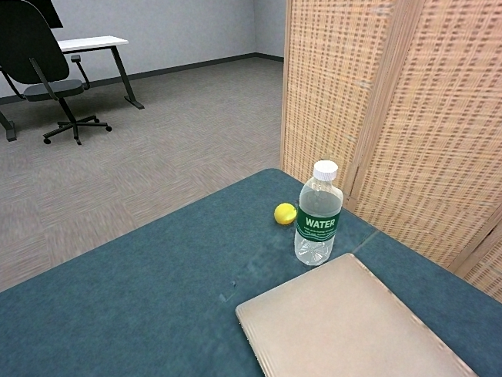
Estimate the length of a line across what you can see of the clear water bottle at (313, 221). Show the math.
True span ≈ 6.1 cm
Opposite edges: (297, 218), (337, 226)
Span in the image = √((337 - 297)² + (226 - 218)²) = 41 px
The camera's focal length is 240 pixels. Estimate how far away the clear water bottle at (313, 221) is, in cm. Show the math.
Distance from the camera = focal length · true span / span in the image = 240 · 6.1 / 41 = 35.7 cm
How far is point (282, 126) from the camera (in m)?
1.16
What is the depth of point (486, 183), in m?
0.76
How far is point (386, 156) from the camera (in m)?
0.79
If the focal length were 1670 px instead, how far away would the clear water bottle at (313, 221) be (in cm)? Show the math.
Distance from the camera = focal length · true span / span in the image = 1670 · 6.1 / 41 = 248.5 cm
